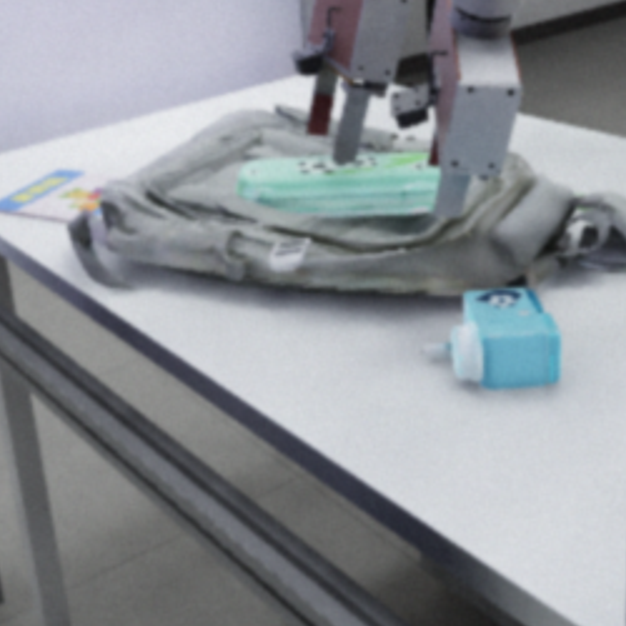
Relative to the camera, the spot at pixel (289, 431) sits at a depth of 813mm.
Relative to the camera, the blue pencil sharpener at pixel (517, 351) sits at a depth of 831mm.
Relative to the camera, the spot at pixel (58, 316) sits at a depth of 2703mm.
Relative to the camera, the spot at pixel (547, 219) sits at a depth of 986mm.
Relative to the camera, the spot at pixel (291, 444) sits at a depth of 816mm.
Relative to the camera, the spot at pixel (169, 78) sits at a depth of 1685mm.
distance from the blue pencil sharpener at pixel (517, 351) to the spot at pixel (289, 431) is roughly 179mm
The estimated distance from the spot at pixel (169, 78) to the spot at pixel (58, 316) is 1159mm.
